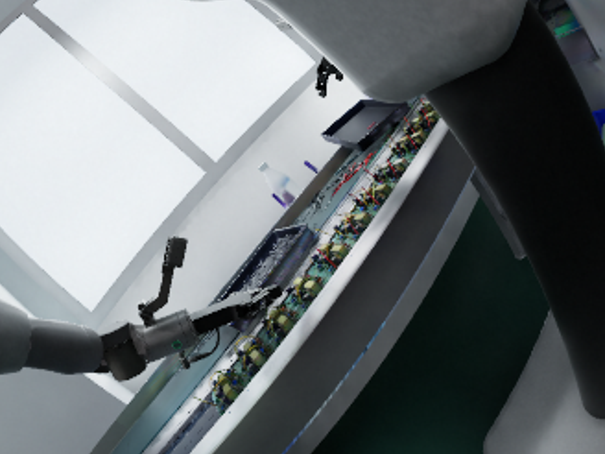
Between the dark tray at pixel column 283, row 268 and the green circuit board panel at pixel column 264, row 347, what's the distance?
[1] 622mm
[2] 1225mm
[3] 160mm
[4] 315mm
[3]
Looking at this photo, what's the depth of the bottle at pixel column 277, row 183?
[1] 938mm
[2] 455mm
[1]
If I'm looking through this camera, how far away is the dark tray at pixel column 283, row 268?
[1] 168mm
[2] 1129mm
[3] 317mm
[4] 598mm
[4]
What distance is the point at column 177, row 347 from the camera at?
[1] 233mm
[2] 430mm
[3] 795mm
[2]
